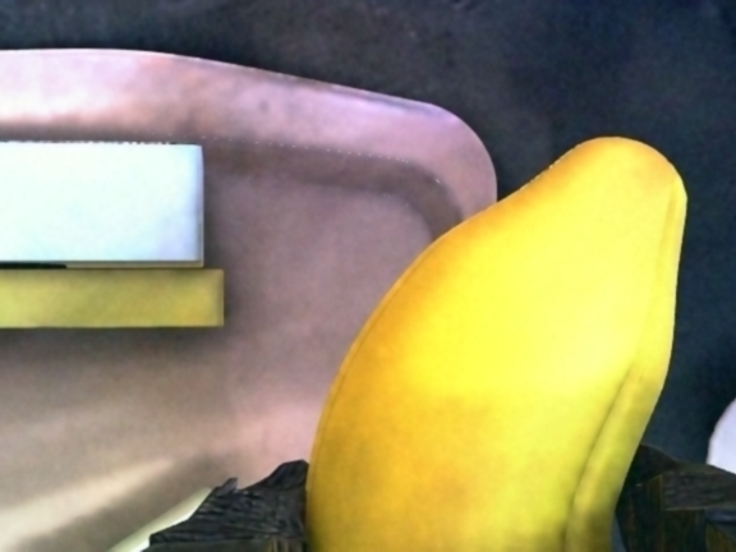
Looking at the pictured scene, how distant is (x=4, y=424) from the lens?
236 millimetres

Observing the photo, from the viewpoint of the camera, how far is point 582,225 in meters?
0.13

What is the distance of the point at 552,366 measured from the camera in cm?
12.1

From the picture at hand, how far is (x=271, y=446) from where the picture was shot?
0.24 m

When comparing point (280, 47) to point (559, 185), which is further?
point (280, 47)

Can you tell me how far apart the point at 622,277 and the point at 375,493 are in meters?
0.04

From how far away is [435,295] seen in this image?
12.7 centimetres

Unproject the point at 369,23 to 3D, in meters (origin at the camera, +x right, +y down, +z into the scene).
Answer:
(0.000, -0.055, 0.252)

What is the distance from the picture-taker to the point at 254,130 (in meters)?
0.24

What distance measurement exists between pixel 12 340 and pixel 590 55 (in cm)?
13.8

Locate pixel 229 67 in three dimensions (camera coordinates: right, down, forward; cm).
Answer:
(-2.8, -4.2, 23.6)

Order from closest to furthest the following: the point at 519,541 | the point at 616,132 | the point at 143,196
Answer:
the point at 519,541, the point at 143,196, the point at 616,132

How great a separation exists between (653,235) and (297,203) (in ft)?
0.41

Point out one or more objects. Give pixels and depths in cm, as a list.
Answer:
- yellow banana [525, 436]: 12.0 cm

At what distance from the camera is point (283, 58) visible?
249 mm

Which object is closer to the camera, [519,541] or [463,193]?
[519,541]

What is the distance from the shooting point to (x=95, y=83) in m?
0.23

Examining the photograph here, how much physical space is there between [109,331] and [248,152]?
4.7 centimetres
